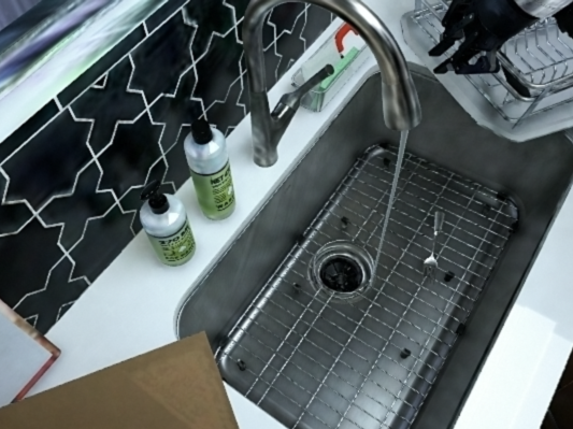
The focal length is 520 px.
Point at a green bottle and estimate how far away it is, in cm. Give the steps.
Position in the image: (167, 243)
Edge pixels: (148, 237), (190, 223)
Span in the image = sqrt((190 - 148)**2 + (237 - 223)**2) = 44 px
True span ~ 6.5 cm
Depth = focal length * true span / span in the image = 520 * 6.5 / 44 = 76.8 cm
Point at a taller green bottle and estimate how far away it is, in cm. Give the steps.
Position in the image: (214, 174)
Edge pixels: (192, 179), (230, 170)
Span in the image = sqrt((230 - 192)**2 + (179 - 170)**2) = 39 px
True span ~ 6.0 cm
Depth = focal length * true span / span in the image = 520 * 6.0 / 39 = 80.0 cm
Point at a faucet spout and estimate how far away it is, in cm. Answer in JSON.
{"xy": [400, 83], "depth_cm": 60.5}
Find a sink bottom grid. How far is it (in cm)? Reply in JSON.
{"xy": [382, 145], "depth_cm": 121.1}
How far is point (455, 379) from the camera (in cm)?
81.6
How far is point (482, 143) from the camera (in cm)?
107.3
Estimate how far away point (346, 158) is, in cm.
116.4
